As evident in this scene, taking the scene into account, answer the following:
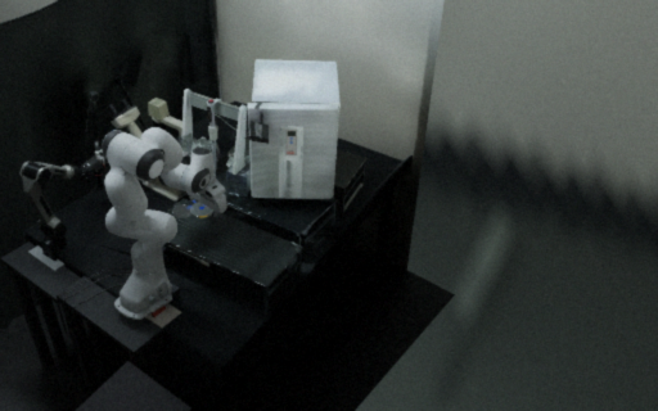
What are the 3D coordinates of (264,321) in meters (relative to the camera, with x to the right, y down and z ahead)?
(-0.243, 0.436, 2.632)

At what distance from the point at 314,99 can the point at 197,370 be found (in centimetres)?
111.0

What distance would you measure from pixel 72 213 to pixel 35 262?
29.0 cm

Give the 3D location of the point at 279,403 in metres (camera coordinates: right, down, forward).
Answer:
(-0.227, 0.909, 3.215)

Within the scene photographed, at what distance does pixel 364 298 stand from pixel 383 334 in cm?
26.2

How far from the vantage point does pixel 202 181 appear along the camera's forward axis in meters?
2.599

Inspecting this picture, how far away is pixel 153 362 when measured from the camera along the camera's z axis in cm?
268.7

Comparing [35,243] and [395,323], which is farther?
[395,323]

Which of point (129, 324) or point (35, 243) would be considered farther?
point (35, 243)

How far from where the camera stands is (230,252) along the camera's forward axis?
269.6 centimetres

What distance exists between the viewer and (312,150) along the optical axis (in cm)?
276.4

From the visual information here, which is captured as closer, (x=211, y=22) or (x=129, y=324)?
(x=129, y=324)

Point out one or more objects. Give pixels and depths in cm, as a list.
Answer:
- white pipette (212, 104): 280.9 cm
- beige microscope (124, 121): 313.7 cm
- white mini fridge (305, 170): 282.2 cm

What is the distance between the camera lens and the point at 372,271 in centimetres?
390.9

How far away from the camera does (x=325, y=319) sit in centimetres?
362.5

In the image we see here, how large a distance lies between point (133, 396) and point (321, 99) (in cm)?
127.7

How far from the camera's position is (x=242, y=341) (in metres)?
2.557

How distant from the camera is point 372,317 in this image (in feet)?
11.946
